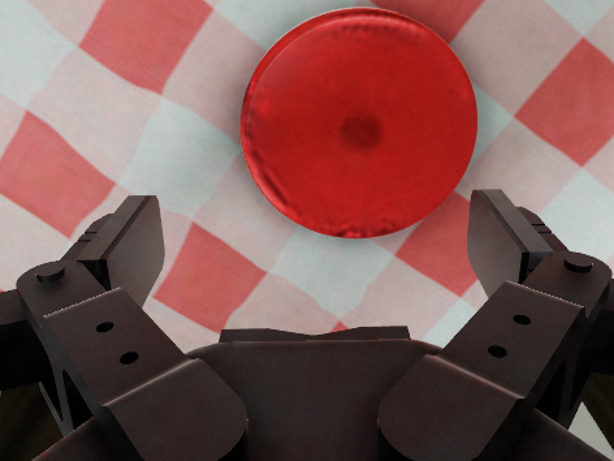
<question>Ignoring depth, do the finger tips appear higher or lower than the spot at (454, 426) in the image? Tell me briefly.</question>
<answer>The finger tips are higher in the image.</answer>
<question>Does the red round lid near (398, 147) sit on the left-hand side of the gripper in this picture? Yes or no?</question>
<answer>No</answer>
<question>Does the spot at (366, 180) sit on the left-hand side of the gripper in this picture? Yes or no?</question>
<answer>No</answer>
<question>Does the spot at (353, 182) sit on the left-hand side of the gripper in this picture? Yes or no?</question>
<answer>No</answer>
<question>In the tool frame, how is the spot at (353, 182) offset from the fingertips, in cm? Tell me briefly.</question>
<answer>Shift 1.6cm to the right, 1.7cm down and 6.7cm forward.</answer>
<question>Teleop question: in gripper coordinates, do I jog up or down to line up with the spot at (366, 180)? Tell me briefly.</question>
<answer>Move down.</answer>
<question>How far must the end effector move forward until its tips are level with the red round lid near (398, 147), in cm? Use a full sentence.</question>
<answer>The forward distance from the fingertips along the tool axis to the red round lid near (398, 147) is 6.7cm.</answer>
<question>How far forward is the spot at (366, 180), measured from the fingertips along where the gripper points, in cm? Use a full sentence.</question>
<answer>Counting only the direction the gripper points, the spot at (366, 180) is ahead of the jaw tips by 6.7cm.</answer>
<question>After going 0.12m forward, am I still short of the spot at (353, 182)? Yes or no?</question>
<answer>No</answer>
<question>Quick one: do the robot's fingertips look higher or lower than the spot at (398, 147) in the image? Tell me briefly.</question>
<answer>The robot's fingertips are lower in the image.</answer>
